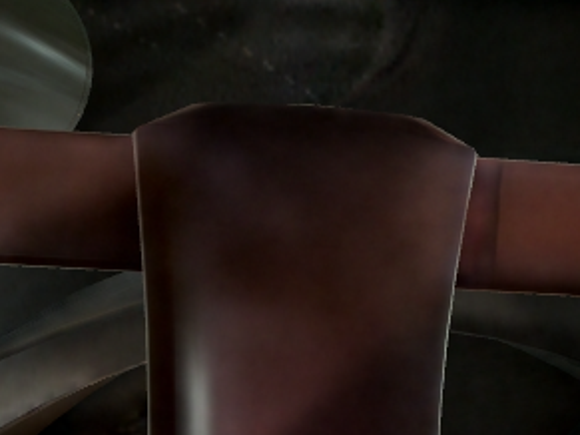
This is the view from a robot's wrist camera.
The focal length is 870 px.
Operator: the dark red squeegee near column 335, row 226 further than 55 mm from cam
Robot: yes
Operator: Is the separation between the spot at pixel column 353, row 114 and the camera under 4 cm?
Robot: no
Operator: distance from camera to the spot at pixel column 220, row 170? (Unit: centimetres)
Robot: 7.7
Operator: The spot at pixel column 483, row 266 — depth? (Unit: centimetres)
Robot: 8.7
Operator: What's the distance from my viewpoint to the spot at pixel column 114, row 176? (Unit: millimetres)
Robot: 86
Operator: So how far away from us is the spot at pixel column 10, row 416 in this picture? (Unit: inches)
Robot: 6.8
